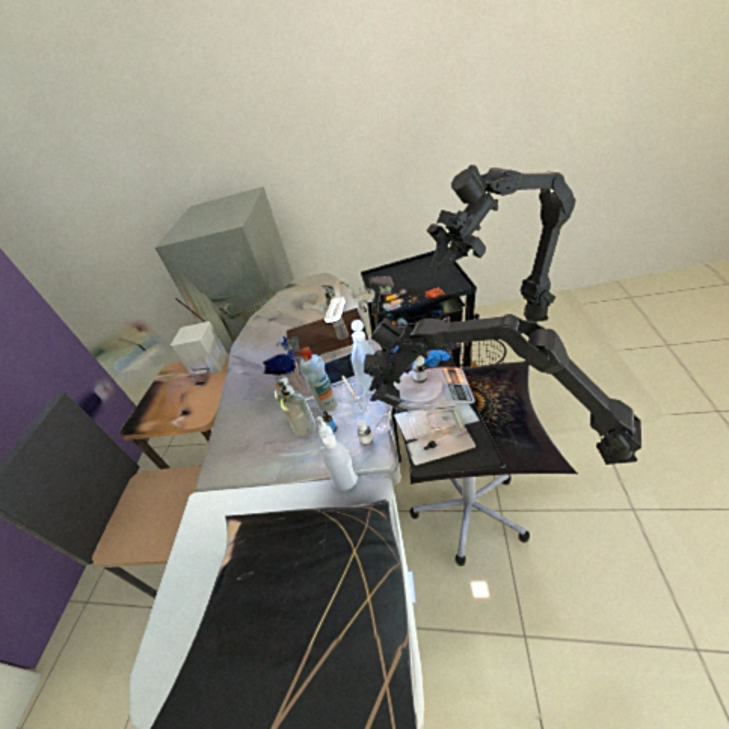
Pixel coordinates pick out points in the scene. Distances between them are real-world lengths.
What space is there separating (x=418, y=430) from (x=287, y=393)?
1.337 ft

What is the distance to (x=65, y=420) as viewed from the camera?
50.32 inches

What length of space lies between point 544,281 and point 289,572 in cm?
117.0

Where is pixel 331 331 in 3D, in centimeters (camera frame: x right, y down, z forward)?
(-14.9, -13.1, 164.6)

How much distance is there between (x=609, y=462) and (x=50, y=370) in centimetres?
245.0

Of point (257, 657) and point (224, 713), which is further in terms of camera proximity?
point (257, 657)

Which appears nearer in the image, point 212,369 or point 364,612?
point 364,612

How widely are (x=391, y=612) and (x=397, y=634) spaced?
3.8 cm

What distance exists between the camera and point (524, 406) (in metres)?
1.258

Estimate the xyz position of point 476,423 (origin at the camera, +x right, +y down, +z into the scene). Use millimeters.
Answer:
(313, 176, 1107)

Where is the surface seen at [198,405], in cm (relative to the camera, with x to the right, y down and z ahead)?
(-73.0, 18.2, 158.0)

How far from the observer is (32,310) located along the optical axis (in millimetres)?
1854

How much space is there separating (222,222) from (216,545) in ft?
5.477

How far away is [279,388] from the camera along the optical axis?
47.56 inches

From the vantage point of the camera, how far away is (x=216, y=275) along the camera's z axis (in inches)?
81.04

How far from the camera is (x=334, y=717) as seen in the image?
50.9cm

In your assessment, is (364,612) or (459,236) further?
(459,236)

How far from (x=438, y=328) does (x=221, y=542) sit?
80.0 cm

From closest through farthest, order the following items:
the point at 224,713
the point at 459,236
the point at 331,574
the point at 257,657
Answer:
the point at 224,713 < the point at 257,657 < the point at 331,574 < the point at 459,236

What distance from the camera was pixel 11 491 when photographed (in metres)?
1.031

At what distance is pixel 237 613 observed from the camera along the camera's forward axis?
613 millimetres

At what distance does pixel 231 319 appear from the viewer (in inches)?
87.67

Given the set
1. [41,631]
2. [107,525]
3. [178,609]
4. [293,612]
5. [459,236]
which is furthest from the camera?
[41,631]
